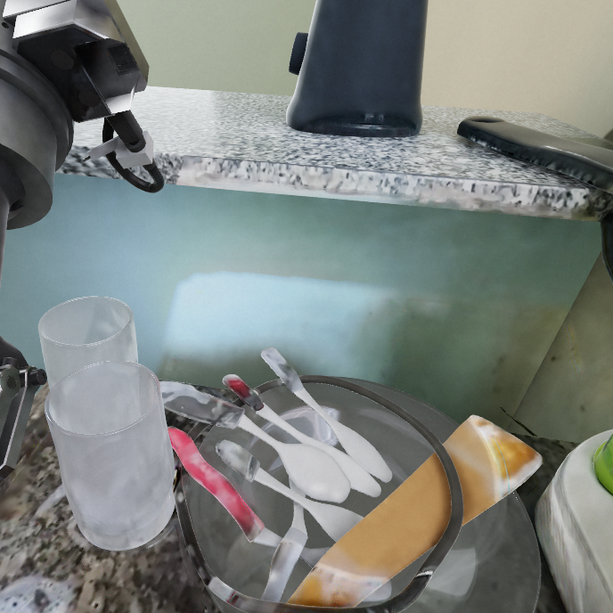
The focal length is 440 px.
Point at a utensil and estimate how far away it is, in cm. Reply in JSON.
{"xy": [282, 557], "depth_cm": 27.4}
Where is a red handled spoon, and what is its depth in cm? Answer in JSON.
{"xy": [242, 517], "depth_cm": 29.1}
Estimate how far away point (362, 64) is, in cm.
45.3
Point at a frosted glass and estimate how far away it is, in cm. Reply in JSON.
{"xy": [102, 463], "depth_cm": 24.9}
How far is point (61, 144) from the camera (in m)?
0.192
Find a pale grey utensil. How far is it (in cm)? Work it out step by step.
Pixel: (363, 450)
Endpoints: (262, 351), (390, 480)
Span in pixels = sqrt((390 - 262)**2 + (480 - 351)**2) = 182 px
Physical span ~ 14.9 cm
Distance = focal length * physical span / span in pixels = 440 * 14.9 / 182 = 36.0 cm
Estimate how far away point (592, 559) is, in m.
0.263
